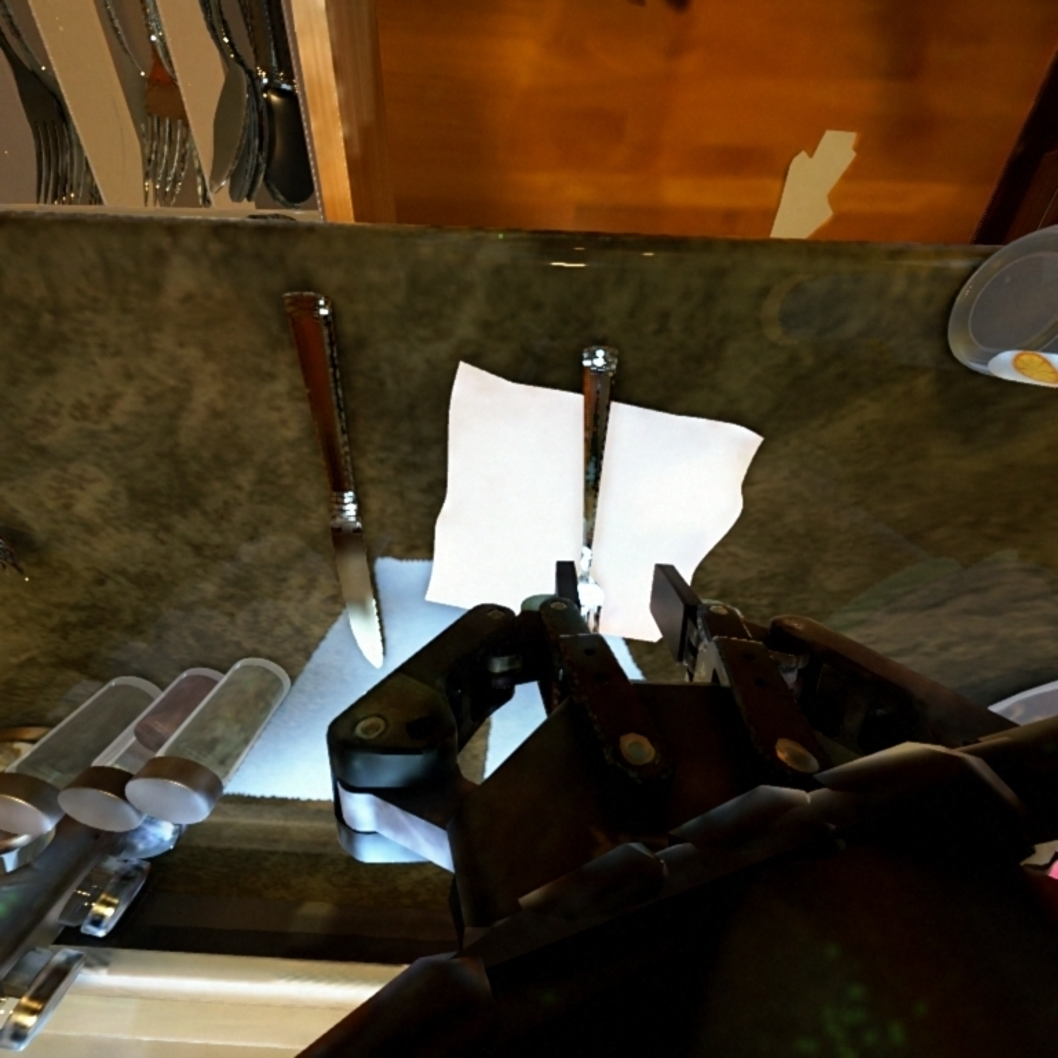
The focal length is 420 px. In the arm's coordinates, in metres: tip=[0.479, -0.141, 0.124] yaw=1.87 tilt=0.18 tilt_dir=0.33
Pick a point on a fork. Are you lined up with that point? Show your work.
Fork: pixel (167, 92)
Spot straight below the gripper: (594, 513)
Gap right in the picture ≈ -0.271 m
Gap up in the picture ≈ 0.212 m
Picture right, in the arm's axes = (cos(yaw), sin(yaw)) = (cos(1.87), sin(1.87)) = (-0.295, 0.956)
Picture up, in the arm's axes = (-sin(yaw), cos(yaw)) = (-0.956, -0.295)
Move = gap right × picture right + gap up × picture up = -0.271 × (-0.295, 0.956) + 0.212 × (-0.956, -0.295) = (-0.123, -0.322) m
Goal = tip + move = (0.479, -0.141) + (-0.123, -0.322) = (0.356, -0.463) m
Distance to move = √((-0.123)² + (-0.322)²) = 0.345 m
Lined up (within 0.02 m)? 0.345 ≥ 0.02, so no
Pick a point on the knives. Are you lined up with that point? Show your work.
Knives: pixel (354, 559)
Spot straight below the gripper: (594, 513)
Gap right in the picture ≈ -0.141 m
Gap up in the picture ≈ -0.039 m
Picture right, in the arm's axes = (cos(yaw), sin(yaw)) = (cos(1.87), sin(1.87)) = (-0.295, 0.956)
Picture up, in the arm's axes = (-sin(yaw), cos(yaw)) = (-0.956, -0.295)
Move = gap right × picture right + gap up × picture up = -0.141 × (-0.295, 0.956) + (-0.039) × (-0.956, -0.295) = (0.079, -0.123) m
Goal = tip + move = (0.479, -0.141) + (0.079, -0.123) = (0.558, -0.264) m
Distance to move = √(0.079² + (-0.123)²) = 0.146 m
Lined up (within 0.02 m)? 0.146 ≥ 0.02, so no
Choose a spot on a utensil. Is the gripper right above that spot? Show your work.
Utensil: pixel (256, 26)
Spot straight below the gripper: (594, 513)
Gap right in the picture ≈ -0.199 m
Gap up in the picture ≈ 0.236 m
Picture right, in the arm's axes = (cos(yaw), sin(yaw)) = (cos(1.87), sin(1.87)) = (-0.295, 0.956)
Picture up, in the arm's axes = (-sin(yaw), cos(yaw)) = (-0.956, -0.295)
Move = gap right × picture right + gap up × picture up = -0.199 × (-0.295, 0.956) + 0.236 × (-0.956, -0.295) = (-0.167, -0.260) m
Goal = tip + move = (0.479, -0.141) + (-0.167, -0.260) = (0.312, -0.401) m
Distance to move = √((-0.167)² + (-0.260)²) = 0.309 m
Lined up (within 0.02 m)? 0.309 ≥ 0.02, so no
